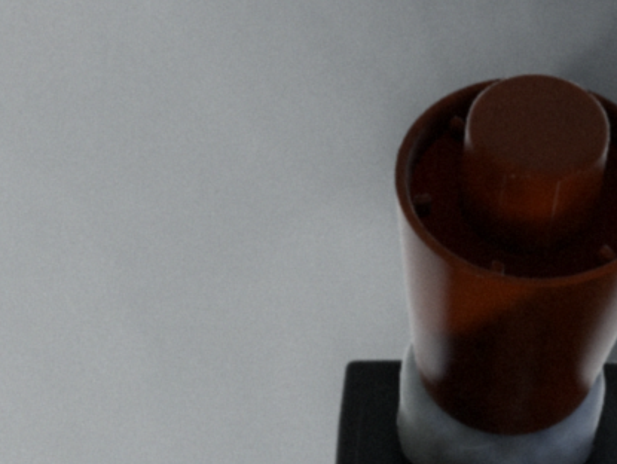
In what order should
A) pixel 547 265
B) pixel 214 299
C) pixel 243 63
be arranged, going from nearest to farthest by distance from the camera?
pixel 547 265
pixel 243 63
pixel 214 299

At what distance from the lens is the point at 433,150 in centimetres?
9.1

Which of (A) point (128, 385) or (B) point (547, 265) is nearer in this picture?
(B) point (547, 265)

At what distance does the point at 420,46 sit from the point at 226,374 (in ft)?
0.187

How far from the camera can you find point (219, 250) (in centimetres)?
14.1

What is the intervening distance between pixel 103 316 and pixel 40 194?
0.82 inches

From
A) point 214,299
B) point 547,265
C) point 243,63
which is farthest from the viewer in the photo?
point 214,299

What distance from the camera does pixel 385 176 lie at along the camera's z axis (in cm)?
13.1

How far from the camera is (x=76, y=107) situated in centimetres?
12.6

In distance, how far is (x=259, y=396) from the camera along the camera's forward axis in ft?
0.532

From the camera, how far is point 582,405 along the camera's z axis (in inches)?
4.02

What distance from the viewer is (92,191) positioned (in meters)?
0.135

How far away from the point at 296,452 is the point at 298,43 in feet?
0.232

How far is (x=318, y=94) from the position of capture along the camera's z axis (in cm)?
12.3

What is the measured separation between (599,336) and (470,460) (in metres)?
0.018

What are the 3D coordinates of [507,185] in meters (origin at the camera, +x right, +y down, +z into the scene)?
(0.012, -0.003, 0.081)

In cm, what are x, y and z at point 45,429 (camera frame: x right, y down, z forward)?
(-3.4, 2.6, 17.1)

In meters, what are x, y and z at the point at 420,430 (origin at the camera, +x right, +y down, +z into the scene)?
(0.009, 0.016, 0.105)

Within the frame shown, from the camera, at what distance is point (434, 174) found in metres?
0.090

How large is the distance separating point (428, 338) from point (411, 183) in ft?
0.039

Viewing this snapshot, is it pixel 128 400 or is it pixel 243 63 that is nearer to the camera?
pixel 243 63
